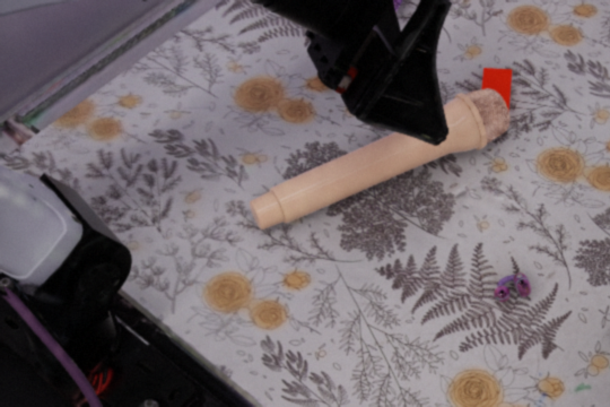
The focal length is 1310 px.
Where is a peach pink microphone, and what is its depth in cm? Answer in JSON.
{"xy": [359, 167], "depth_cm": 108.5}
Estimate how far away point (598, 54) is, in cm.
120.4
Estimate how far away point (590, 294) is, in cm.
103.4
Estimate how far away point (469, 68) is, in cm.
120.0
